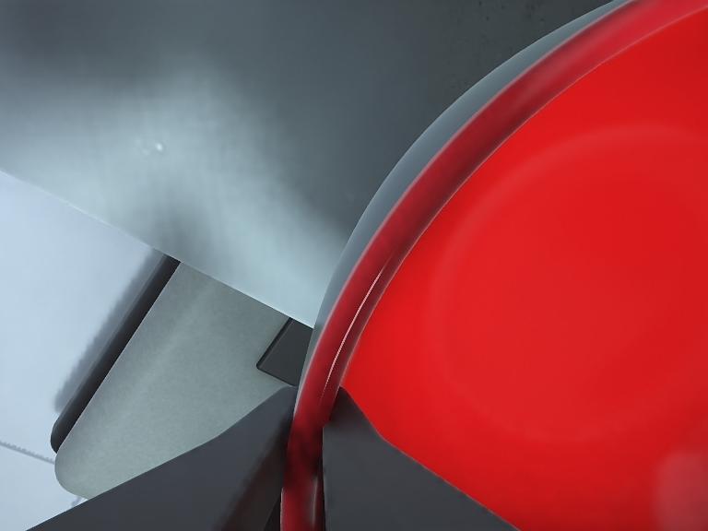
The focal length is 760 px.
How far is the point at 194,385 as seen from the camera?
94.3cm

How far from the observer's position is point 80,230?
104.3 cm

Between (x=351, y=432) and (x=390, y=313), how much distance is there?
0.07 m

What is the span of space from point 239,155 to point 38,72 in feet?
0.20

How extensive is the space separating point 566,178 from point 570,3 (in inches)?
3.73

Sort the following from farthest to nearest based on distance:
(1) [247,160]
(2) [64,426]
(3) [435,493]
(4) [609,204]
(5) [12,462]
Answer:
(5) [12,462], (2) [64,426], (1) [247,160], (4) [609,204], (3) [435,493]

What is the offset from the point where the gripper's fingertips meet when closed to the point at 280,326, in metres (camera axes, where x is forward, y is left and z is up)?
(0.805, 0.083, -0.049)

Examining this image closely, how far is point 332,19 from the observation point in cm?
22.4

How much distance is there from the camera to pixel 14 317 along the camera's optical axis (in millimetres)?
1073

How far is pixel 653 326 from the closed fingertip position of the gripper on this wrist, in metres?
0.10

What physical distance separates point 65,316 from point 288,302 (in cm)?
91.9

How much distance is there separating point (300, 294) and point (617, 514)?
119 millimetres

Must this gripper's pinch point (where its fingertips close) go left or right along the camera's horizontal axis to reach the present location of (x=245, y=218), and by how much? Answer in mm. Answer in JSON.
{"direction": "left", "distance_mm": 28}

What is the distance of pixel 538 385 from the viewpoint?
18.9cm

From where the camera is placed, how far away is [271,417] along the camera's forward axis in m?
0.10

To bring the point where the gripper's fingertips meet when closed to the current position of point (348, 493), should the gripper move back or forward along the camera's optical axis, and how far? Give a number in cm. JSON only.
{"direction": "back", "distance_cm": 5.8}

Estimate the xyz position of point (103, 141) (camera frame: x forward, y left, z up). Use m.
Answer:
(0.224, 0.074, 0.037)

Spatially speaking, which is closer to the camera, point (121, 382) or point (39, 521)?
point (121, 382)

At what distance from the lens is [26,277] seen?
1053mm

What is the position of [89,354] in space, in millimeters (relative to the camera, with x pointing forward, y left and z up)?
(1119, 389, -131)

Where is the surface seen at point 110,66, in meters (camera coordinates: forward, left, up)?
(0.216, 0.069, 0.057)

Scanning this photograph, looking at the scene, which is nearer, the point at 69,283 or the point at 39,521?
the point at 69,283

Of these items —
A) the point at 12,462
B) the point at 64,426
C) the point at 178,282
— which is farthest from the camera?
the point at 12,462

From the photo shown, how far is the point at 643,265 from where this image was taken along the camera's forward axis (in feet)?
0.60

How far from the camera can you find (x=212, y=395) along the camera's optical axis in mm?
954

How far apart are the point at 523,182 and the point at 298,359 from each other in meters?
0.80

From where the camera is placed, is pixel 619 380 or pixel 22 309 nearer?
pixel 619 380
